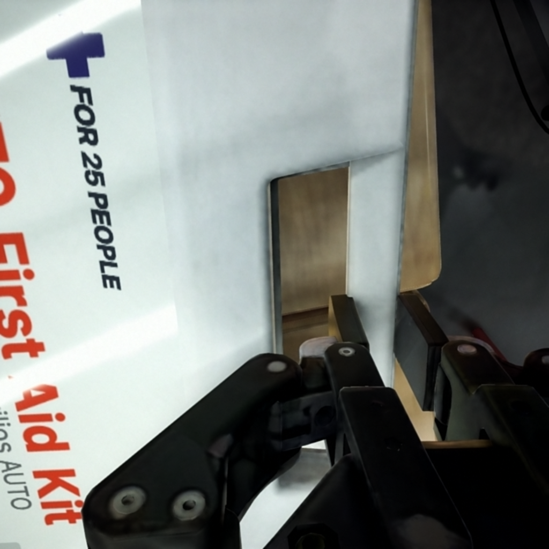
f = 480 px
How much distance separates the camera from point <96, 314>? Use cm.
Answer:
13.6
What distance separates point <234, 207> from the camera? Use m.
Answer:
0.129
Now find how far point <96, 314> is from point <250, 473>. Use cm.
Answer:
6.1
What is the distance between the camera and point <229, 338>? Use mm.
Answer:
141
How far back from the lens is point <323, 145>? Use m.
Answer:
0.131
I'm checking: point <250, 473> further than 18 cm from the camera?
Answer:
nope
